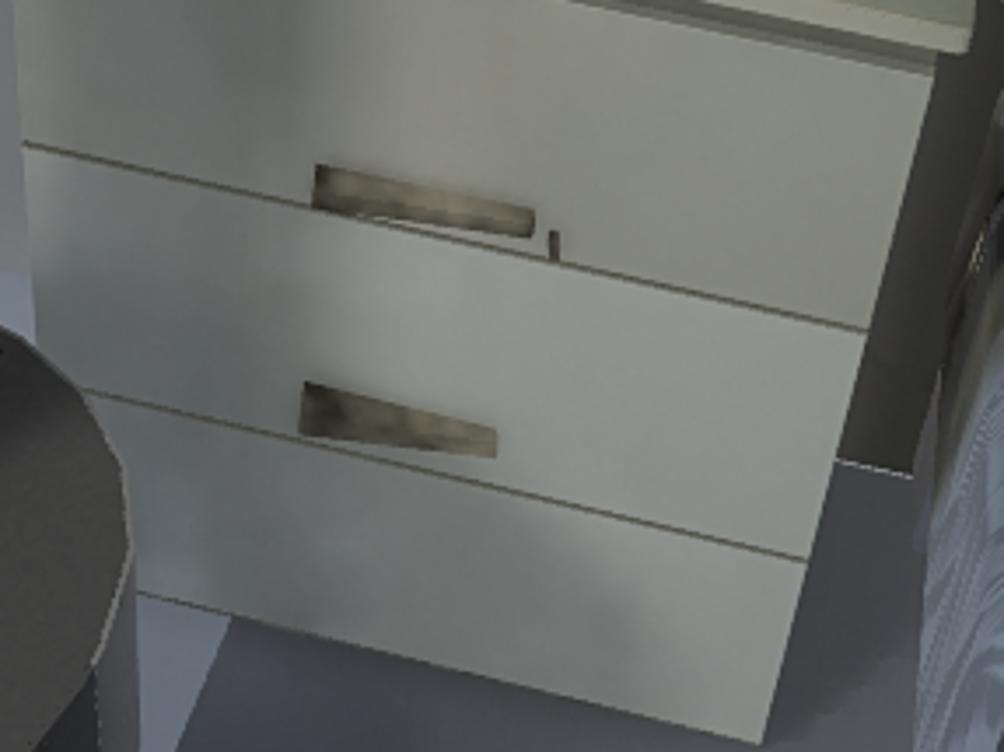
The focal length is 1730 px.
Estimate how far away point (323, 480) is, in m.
1.209
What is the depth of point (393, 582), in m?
1.247
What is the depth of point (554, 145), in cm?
102.9
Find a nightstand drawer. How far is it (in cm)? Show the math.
Position in the image: (285, 306)
Edge pixels: (28, 232), (842, 424)
Span in pixels = sqrt((842 - 28)^2 + (424 - 232)^2) = 836 px
Actual span: about 54.8 cm
Depth = focal length * actual span / span in pixels = 1730 * 54.8 / 836 = 113.4 cm
